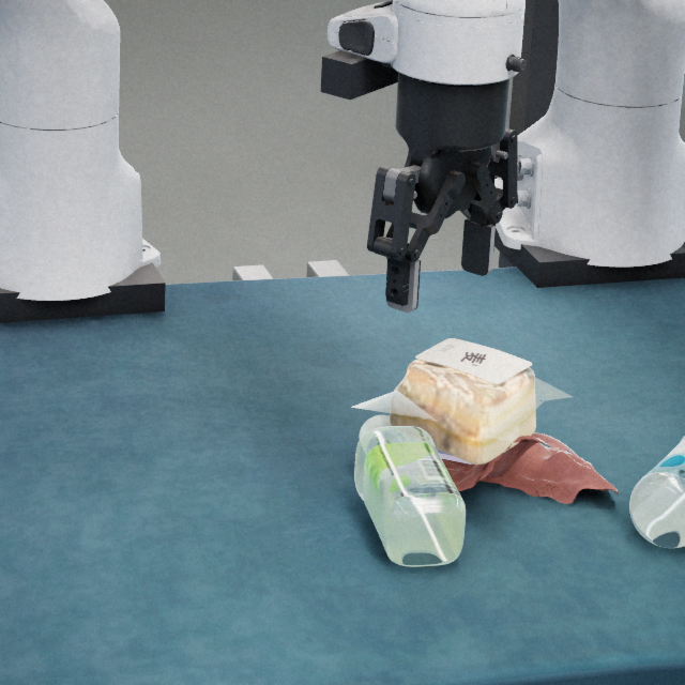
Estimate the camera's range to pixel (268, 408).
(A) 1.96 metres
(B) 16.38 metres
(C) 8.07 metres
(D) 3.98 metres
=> A
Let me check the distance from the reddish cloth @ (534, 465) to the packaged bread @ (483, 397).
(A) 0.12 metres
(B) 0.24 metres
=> A
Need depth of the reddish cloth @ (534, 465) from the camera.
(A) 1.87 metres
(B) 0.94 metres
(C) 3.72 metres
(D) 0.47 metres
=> A
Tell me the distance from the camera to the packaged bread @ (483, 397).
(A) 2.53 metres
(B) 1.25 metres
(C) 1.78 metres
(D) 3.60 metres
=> C
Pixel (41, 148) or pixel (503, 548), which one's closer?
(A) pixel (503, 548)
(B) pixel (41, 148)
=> A
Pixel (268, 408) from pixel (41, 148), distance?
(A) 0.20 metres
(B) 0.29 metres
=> B
